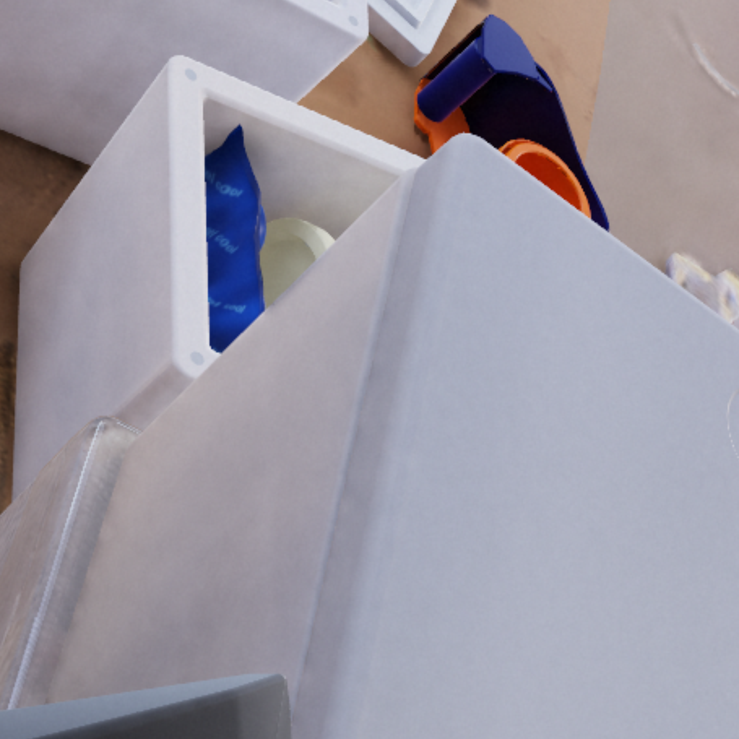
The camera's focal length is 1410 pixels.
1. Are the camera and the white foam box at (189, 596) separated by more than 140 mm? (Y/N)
Y
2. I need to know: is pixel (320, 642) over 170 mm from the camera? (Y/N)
Y
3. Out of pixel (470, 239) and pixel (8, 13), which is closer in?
It's pixel (470, 239).
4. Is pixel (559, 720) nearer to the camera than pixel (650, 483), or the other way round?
The closer one is pixel (559, 720).
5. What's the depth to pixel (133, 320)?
That's 541 mm.
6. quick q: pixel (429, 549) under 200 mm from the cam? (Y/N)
N
